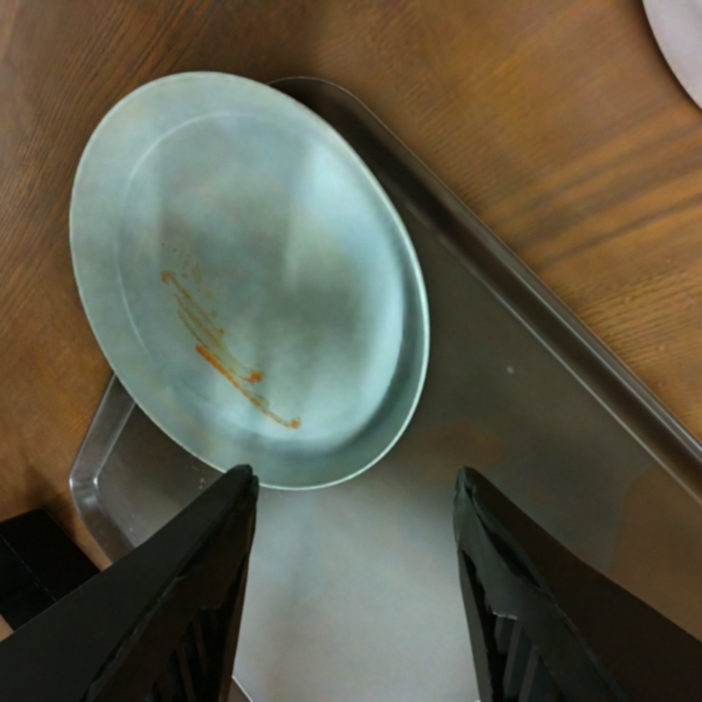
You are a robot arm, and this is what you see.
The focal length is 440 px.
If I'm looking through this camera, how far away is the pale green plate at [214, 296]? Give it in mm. 218 mm
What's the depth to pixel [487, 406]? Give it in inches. 7.0 in
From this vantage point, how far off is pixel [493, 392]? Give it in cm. 17.5 cm
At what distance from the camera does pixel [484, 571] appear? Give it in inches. 2.9 in
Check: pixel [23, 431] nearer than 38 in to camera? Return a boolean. true
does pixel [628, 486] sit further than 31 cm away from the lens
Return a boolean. false
